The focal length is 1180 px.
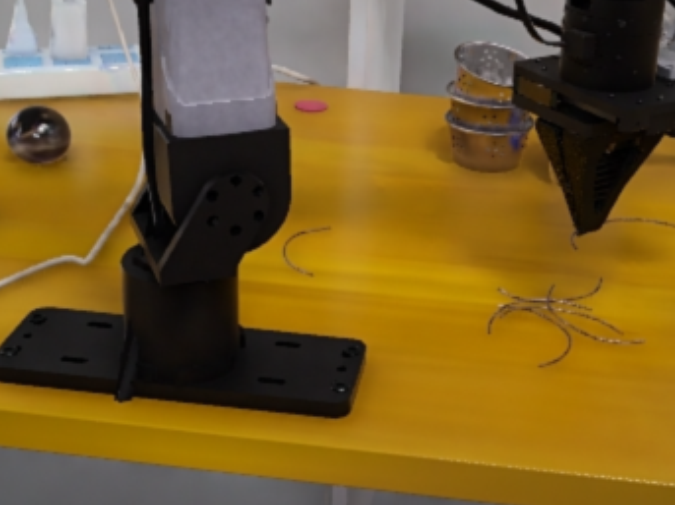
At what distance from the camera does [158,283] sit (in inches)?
24.22

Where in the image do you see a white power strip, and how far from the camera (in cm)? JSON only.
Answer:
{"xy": [46, 77], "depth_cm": 107.7}

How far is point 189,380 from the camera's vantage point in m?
0.636

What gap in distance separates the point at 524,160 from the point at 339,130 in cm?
16.7

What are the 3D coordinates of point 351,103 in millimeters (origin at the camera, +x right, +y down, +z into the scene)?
(13, -141, 1108)

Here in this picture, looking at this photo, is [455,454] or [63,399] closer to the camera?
[455,454]

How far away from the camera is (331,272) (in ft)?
2.577

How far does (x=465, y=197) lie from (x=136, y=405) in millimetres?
364

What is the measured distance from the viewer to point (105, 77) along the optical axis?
42.95 inches

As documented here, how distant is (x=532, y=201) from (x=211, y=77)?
1.297 ft

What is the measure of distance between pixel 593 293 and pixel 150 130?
0.319 metres

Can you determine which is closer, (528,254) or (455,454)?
(455,454)

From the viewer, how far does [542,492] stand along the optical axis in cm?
59.6

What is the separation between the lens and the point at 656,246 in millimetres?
837

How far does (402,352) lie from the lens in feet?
2.271

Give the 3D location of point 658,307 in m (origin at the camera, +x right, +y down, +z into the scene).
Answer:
(0.208, 0.036, 0.752)

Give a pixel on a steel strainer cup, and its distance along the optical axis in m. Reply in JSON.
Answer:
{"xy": [471, 118], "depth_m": 0.938}

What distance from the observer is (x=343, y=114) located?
1077 mm

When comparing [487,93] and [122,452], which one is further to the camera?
[487,93]
